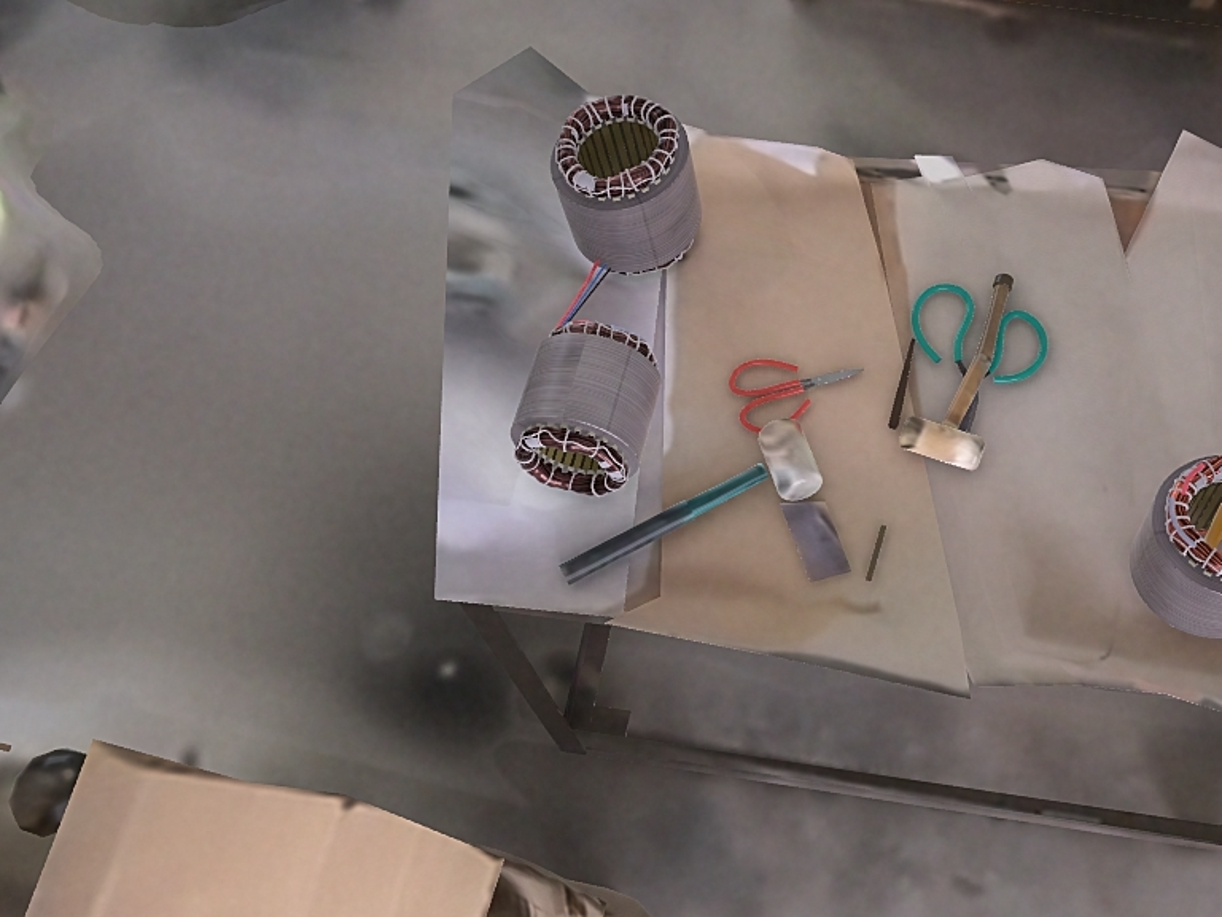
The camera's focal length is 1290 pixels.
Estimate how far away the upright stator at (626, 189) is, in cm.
149.8
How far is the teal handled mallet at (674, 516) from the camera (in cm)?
140.3
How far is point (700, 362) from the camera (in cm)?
151.6
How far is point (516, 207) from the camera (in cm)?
167.0
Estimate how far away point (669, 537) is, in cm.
141.7
